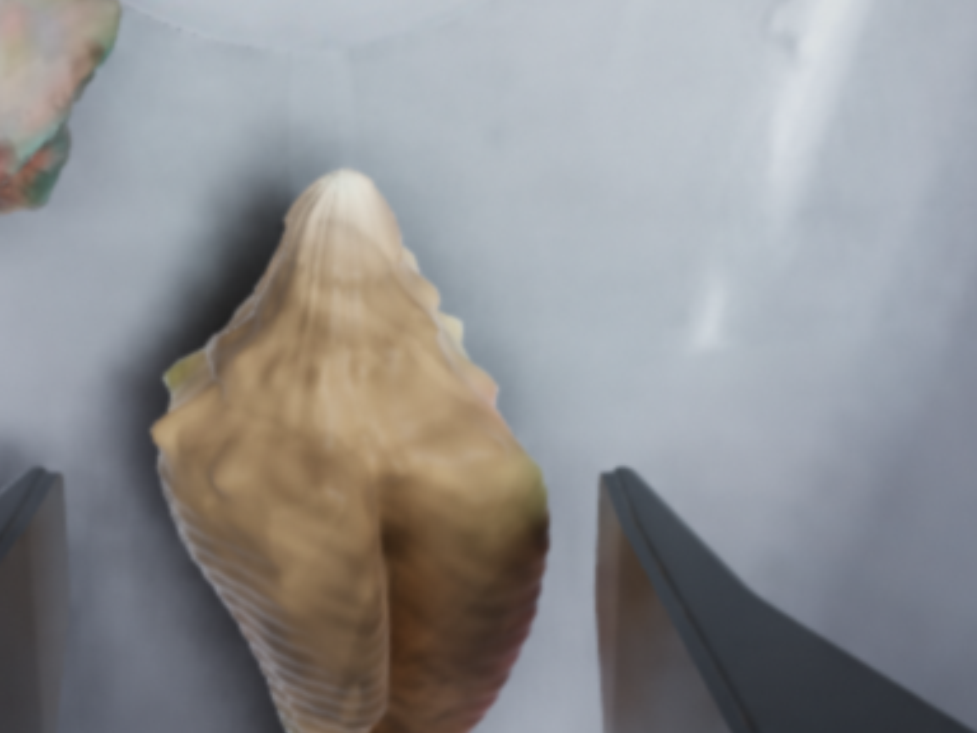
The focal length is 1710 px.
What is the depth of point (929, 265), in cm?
15.5
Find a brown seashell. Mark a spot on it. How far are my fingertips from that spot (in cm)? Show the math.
Where the fingertips would meet: pixel (332, 537), depth ≈ 14.2 cm
Brown seashell: pixel (296, 487), depth ≈ 12.9 cm
Ahead = object depth - fingertip depth = 12.9 - 14.2 = -1.3 cm
Right of the fingertips ≈ -0.2 cm
Down from the fingertips ≈ -0.4 cm
Total distance = √(ahead² + right² + down²) = √((-1.3)² + (-0.2)² + (-0.4)²) = 1.4 cm
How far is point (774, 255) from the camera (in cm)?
16.2
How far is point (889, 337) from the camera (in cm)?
15.8
